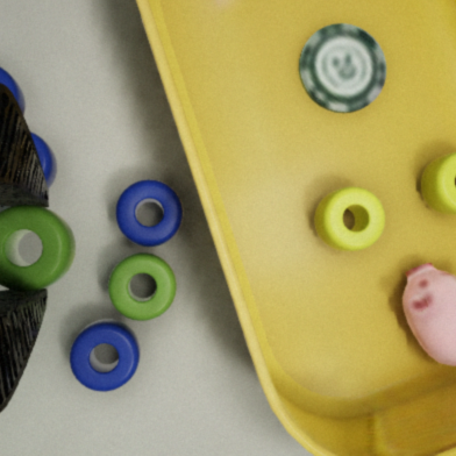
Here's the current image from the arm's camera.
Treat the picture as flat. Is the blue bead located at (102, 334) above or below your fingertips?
below

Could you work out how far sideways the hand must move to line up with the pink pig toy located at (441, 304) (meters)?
right 0.147 meters

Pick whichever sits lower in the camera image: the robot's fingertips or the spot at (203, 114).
the robot's fingertips

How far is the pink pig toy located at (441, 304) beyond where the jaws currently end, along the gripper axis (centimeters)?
6.8 centimeters

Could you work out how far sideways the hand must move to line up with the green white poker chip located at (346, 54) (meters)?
right 0.109 meters

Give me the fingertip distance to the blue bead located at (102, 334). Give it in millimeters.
54 millimeters

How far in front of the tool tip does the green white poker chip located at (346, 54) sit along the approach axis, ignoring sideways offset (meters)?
0.081 meters

